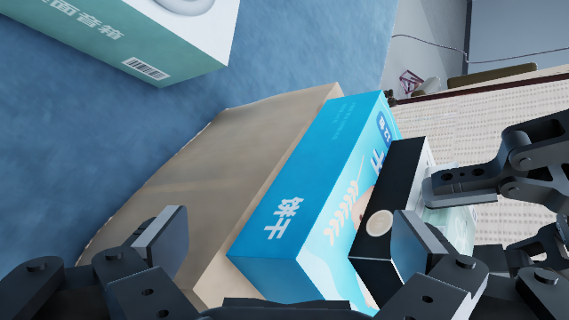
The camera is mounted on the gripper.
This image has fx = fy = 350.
How far would I have to move to get from the spot at [308, 129] to the blue cookie box at [337, 177] in a straight line? I need it in centimeters. -> Around 7.4 cm.
For the spot at [24, 11] and the blue cookie box at [337, 177], which is farther from the camera? -> The spot at [24, 11].
Could you tell me how far apart the spot at [374, 119] and the spot at [371, 120] really are? I need it in centimeters. -> Around 0.6 cm.
